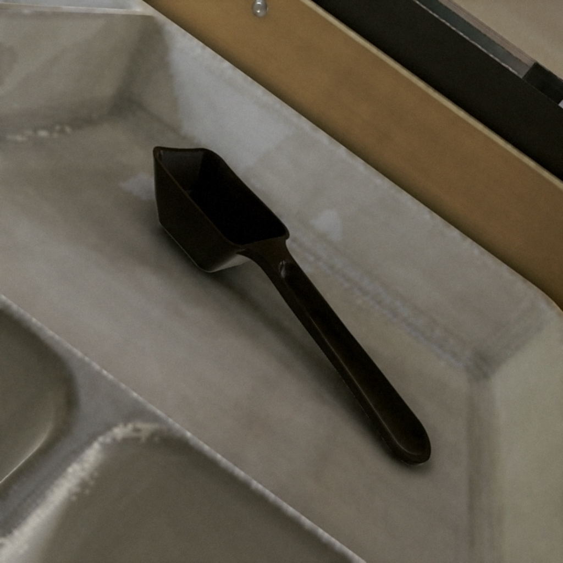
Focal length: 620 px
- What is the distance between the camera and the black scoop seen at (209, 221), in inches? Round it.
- ~9 inches
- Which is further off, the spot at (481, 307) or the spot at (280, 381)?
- the spot at (481, 307)
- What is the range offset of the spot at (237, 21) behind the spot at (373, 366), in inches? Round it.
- ~3 inches
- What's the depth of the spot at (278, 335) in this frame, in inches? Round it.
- ~9 inches
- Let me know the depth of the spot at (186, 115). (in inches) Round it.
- ~12 inches
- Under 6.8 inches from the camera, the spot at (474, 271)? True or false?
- false
